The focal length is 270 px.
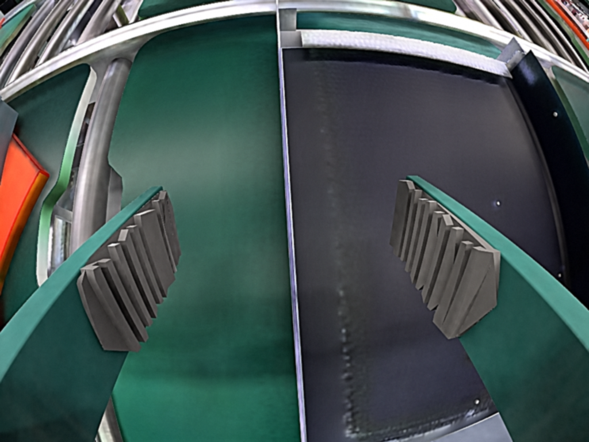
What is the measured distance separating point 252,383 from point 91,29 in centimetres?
55.7

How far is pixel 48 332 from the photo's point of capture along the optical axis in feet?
0.09

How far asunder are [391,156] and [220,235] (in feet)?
0.45

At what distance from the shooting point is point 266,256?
185mm

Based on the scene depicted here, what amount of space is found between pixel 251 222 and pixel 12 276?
0.28 m

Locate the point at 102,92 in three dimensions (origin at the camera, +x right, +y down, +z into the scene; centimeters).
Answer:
(-23.1, -15.5, 24.3)

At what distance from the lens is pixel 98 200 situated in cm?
22.3

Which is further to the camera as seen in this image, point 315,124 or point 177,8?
point 177,8

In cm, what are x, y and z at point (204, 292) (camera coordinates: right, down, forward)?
(-6.3, 5.0, 17.8)

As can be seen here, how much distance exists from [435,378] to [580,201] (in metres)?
0.21

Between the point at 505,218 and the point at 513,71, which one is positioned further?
the point at 513,71

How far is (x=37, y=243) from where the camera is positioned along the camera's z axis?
18.2cm

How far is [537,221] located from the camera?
17.6 centimetres

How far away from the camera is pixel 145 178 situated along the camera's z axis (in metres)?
0.20

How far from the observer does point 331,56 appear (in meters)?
0.21

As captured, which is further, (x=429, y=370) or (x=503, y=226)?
(x=503, y=226)

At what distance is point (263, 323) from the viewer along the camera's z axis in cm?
17.4
